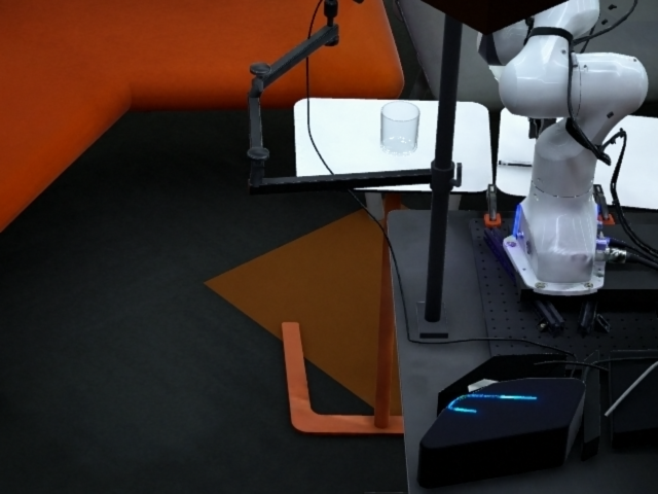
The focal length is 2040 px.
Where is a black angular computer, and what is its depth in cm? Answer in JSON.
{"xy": [453, 445], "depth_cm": 317.5}
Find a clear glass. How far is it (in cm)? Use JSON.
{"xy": [405, 141], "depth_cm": 421.4}
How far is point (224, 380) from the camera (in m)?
4.62
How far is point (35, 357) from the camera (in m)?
4.67
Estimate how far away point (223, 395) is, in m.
4.57
